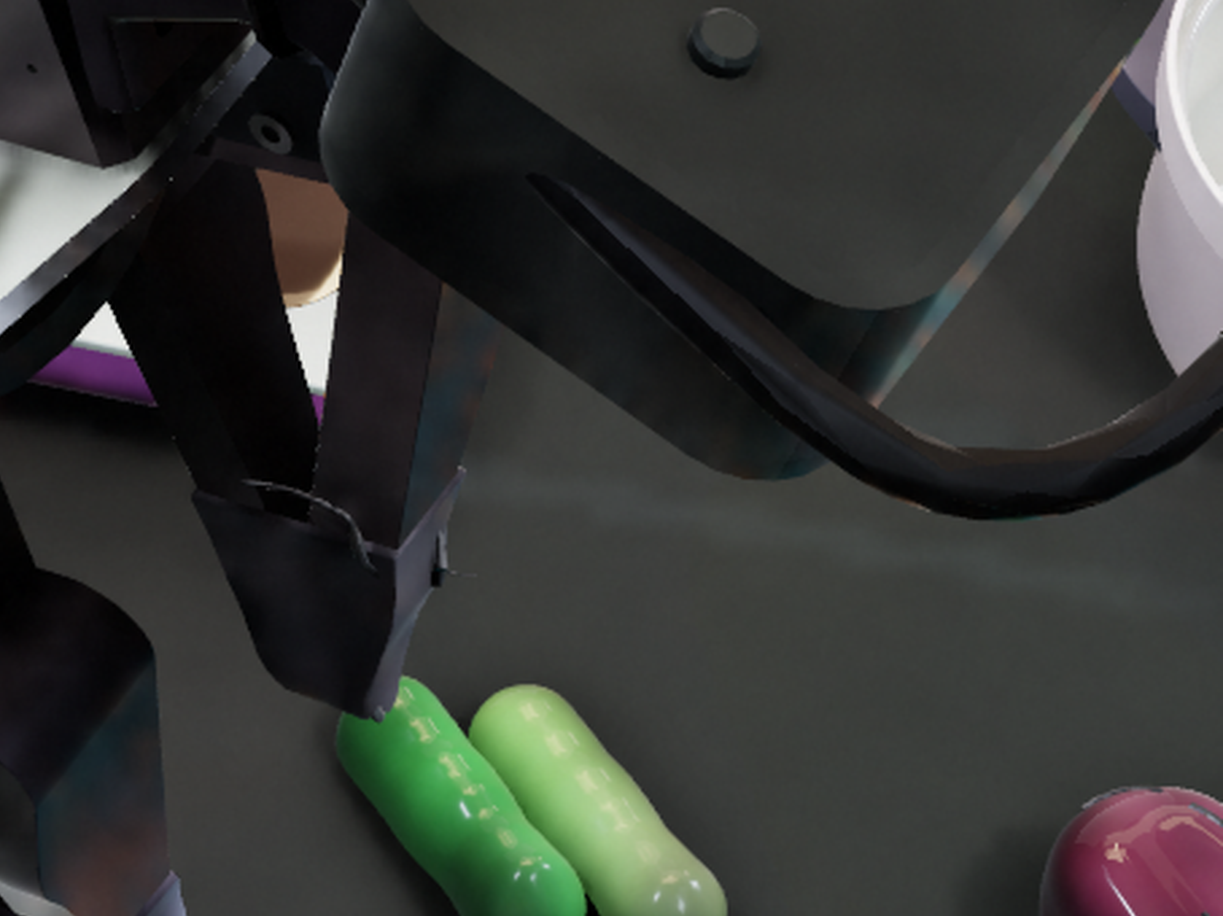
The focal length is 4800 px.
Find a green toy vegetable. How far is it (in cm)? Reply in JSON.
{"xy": [540, 885], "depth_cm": 76.1}
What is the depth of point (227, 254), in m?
0.481
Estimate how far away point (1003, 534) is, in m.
0.825
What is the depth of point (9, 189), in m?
0.393
